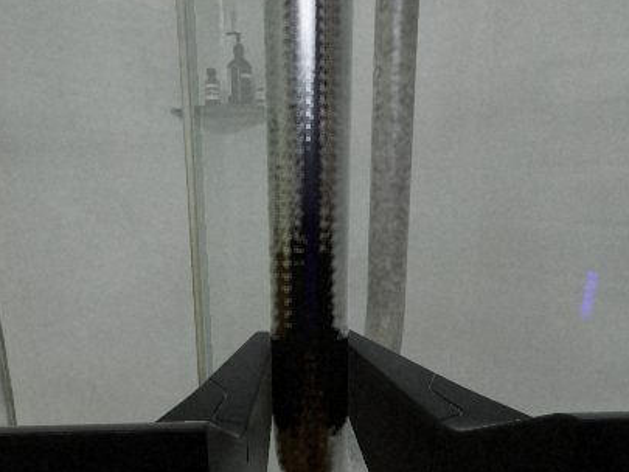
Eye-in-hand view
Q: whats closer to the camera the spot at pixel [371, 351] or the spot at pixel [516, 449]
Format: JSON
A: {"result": "spot at pixel [516, 449]"}
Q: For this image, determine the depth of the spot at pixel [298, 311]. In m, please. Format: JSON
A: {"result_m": 0.081}
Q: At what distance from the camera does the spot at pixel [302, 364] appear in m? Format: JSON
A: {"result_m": 0.083}
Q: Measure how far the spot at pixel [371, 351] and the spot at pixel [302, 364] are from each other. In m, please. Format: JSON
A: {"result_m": 0.017}
